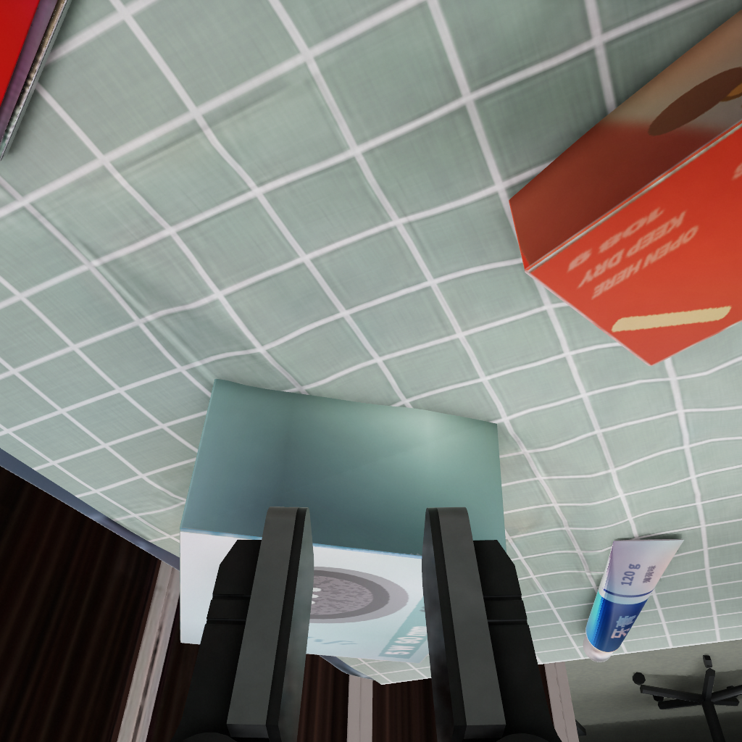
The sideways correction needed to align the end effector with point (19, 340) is 18.7 centimetres left.
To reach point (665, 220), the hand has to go right.
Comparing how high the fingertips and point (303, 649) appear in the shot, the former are higher.
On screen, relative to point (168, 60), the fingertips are lower.
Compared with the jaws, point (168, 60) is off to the left.
